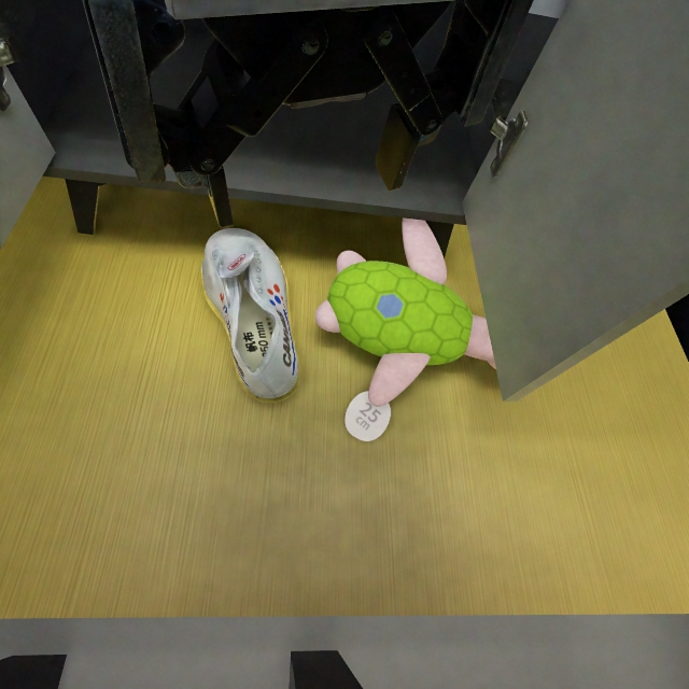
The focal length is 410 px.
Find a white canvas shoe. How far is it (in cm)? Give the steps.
Pixel: (266, 345)
Endpoints: (224, 326), (289, 300)
Size in the image = sqrt((289 - 224)**2 + (326 - 300)**2) = 70 px
Actual size ~ 8.7 cm
Depth = focal length * actual size / size in the image = 410 * 8.7 / 70 = 51.0 cm
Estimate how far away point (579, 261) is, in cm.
28.3
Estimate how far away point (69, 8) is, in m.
0.484
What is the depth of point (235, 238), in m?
0.517
